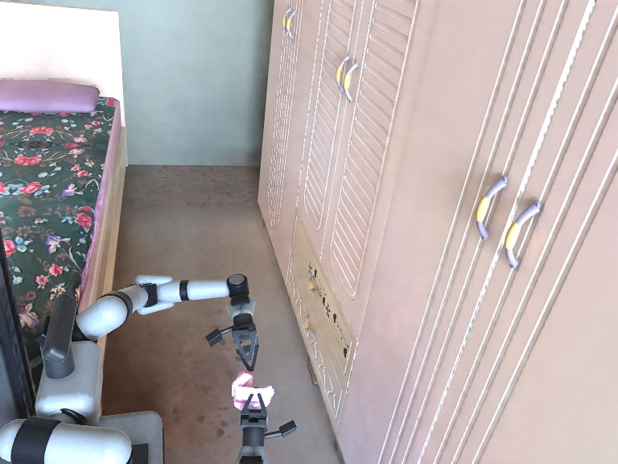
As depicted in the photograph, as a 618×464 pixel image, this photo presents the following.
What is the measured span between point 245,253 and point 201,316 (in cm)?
54.2

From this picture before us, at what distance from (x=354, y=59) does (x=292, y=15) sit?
0.76 meters

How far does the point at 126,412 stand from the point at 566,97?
5.485 feet

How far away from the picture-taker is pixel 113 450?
1.00 meters

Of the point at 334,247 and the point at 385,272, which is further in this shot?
the point at 334,247

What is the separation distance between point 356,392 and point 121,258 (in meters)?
1.51

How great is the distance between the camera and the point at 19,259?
167.2 cm

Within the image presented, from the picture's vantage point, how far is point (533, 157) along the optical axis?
0.77m

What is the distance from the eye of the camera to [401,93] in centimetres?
117.8

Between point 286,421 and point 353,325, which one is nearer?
point 353,325

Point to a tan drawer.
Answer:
(319,296)

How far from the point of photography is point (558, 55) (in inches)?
28.17

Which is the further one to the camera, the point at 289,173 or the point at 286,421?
the point at 289,173

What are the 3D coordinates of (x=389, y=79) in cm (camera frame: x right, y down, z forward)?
(19.2, -36.6, 124.1)

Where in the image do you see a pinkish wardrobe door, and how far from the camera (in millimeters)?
[391,61], 1226 millimeters

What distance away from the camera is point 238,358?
207.3 centimetres

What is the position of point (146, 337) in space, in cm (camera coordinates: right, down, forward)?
(-66.4, 42.8, 210.6)

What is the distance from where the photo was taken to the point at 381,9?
1.27 metres

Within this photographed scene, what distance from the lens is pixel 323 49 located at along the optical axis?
1.74 m
